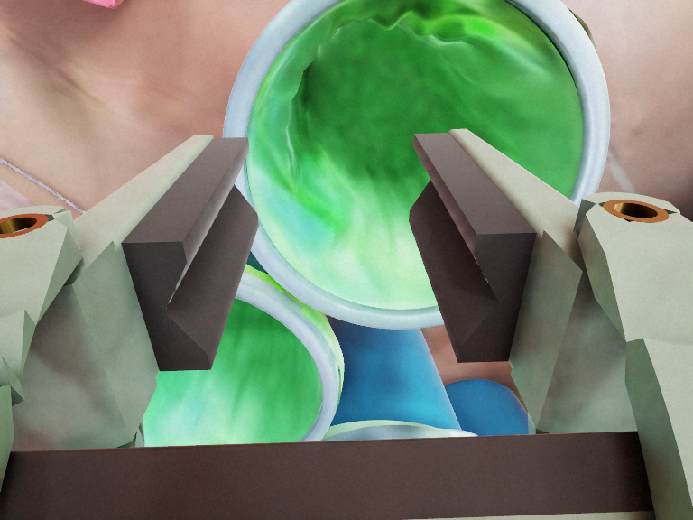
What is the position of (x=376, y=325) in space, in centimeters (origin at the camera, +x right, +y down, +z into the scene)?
(2.5, 5.4, 36.7)

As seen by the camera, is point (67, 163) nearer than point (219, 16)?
No

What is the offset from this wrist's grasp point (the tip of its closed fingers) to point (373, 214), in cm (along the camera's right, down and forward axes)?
(3.0, -2.7, 33.9)

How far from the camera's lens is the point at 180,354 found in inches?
2.51

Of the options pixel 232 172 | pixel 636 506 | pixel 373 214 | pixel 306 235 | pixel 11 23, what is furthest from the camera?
pixel 11 23

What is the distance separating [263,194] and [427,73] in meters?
0.281

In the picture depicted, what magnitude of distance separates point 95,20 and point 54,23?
4.7 cm

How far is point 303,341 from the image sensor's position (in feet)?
1.230

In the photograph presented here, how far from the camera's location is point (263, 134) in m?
0.326

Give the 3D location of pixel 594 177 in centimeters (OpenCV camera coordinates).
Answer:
(17.2, -5.7, 31.0)

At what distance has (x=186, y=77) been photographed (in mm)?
540

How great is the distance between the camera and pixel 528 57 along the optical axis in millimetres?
303

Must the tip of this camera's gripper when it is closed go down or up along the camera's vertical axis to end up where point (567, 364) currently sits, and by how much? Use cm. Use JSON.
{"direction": "down", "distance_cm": 3.0}

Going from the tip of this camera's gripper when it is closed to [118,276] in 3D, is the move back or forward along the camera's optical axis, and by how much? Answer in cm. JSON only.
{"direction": "back", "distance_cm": 4.9}

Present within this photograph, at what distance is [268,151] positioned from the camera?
13.39 inches

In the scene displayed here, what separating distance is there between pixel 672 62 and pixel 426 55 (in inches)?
12.49

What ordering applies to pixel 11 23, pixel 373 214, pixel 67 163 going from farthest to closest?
pixel 67 163 → pixel 11 23 → pixel 373 214

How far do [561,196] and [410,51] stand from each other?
0.489 m

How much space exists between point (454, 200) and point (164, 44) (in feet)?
1.853

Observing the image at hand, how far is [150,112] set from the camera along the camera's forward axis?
0.559m

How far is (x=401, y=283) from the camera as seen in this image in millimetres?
388

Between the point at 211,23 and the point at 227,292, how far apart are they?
0.533 meters

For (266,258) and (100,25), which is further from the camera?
(100,25)

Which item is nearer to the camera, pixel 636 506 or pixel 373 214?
pixel 636 506

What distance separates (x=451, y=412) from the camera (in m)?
0.556

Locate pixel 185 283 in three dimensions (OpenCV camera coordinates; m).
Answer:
(-0.024, 0.003, 0.068)

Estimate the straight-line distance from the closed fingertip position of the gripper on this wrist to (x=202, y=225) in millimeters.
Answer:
46
